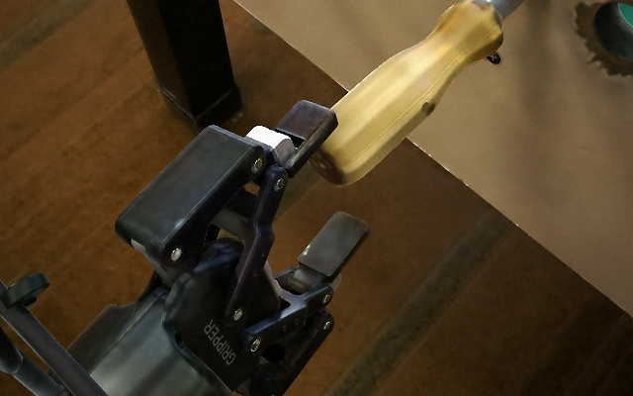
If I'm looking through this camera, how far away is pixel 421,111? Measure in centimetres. 35.9 centimetres
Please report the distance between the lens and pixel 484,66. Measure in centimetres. 50.1 centimetres
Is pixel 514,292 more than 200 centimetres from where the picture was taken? no
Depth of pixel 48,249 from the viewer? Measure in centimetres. 122.6 centimetres
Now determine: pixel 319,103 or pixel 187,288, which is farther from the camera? pixel 319,103
